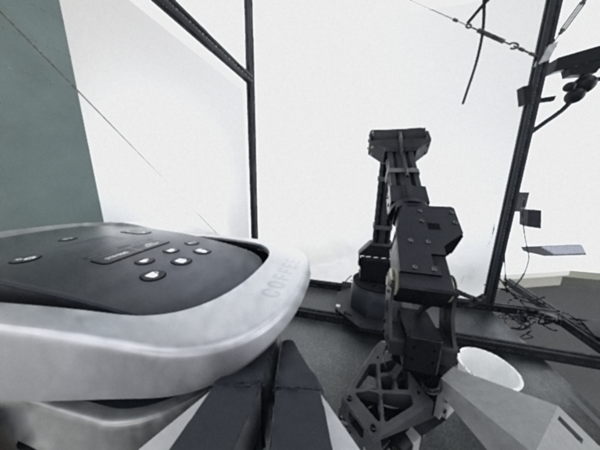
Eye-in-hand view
Query: How far into the scene is the spot at (427,397), counting from the camera, in inches?
Result: 7.6in
Query: I'm checking: the spot at (277,283) further than 8in from the camera?
Result: Nope
Query: Along the viewing direction, how far away is the spot at (112,223), in inches?
Result: 7.6in
Query: Find the distance between the spot at (145,341) and the camera. In inches, please.
Result: 2.2in
Query: distance from camera to the spot at (283,403), in inches?
Result: 1.9in
